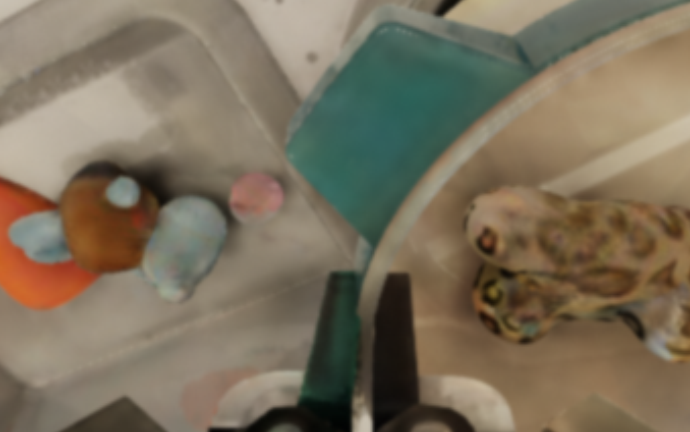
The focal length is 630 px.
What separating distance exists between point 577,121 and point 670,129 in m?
0.025

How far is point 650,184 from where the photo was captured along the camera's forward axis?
15.8 centimetres

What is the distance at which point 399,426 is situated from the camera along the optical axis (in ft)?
0.252

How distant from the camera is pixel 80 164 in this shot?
0.277m

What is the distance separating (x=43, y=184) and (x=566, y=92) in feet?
0.754

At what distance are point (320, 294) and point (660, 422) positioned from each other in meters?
0.168

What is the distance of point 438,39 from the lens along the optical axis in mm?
78

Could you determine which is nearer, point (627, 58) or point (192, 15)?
point (627, 58)

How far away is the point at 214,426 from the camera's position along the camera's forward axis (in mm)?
86

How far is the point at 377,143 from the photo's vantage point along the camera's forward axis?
8.6 centimetres

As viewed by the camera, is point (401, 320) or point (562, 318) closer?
point (401, 320)

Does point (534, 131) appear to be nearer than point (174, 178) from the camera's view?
Yes

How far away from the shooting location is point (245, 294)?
1.041ft

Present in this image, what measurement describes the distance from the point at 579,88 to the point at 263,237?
0.606 ft

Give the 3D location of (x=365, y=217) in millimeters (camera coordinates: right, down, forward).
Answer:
(3, 0, 93)

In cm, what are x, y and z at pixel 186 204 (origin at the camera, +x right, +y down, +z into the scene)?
(-6.5, -0.6, 27.0)

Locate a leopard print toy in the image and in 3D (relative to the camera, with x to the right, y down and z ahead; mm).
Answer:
[654,263], at (70, 11, 139)

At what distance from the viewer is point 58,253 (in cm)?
27.3
